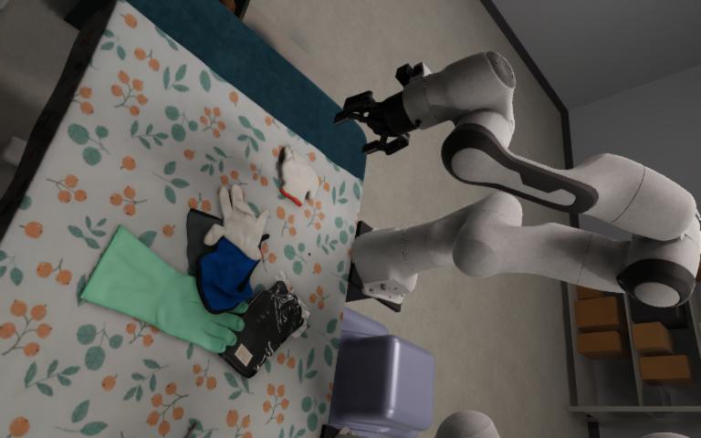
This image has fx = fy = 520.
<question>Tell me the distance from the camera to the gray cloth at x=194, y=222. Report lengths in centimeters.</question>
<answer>The camera is 96.3 centimetres from the gray cloth at x=194, y=222.</answer>
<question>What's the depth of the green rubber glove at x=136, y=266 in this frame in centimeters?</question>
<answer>It's about 85.4 centimetres away.</answer>
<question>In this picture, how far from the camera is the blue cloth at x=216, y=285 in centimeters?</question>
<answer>About 95.6 centimetres from the camera.</answer>
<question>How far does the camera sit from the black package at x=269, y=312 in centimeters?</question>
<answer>Close to 103.7 centimetres.</answer>
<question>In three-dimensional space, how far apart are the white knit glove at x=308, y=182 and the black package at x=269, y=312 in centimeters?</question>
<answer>That's roughly 32.6 centimetres.</answer>
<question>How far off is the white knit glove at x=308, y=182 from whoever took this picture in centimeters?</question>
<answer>It's roughly 120.5 centimetres from the lens.</answer>
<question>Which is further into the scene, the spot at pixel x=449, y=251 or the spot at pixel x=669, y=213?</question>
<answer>The spot at pixel x=449, y=251.</answer>
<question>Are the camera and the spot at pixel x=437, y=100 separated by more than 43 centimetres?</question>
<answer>yep</answer>
